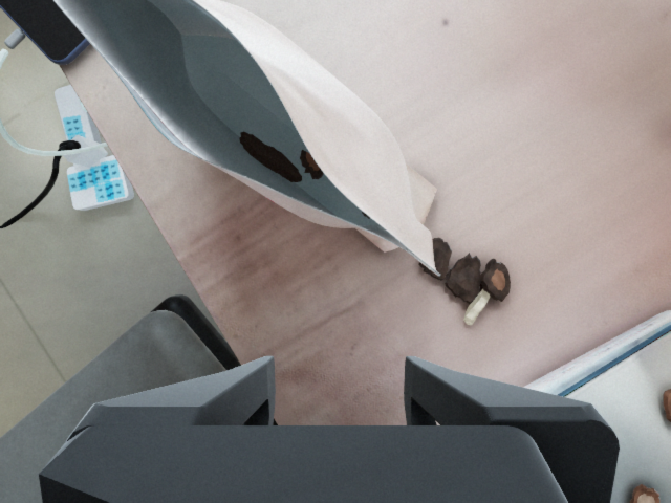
| the surface at <459, 4> horizontal side vs hand | right |
| the surface at <589, 137> left-right relation to gripper | right |
| camera range to the surface at <260, 211> | 39.0 cm |
| the surface at <260, 211> L/R of the gripper | left |
| the surface at <589, 137> forward separation from the jaw tips along the gripper's pointing direction | 24.4 cm |
| forward distance from the fingertips along the gripper's pointing direction to the surface at <459, 4> | 27.0 cm |
| Up or down in image to aim the fingers at the surface at <459, 4> | up |
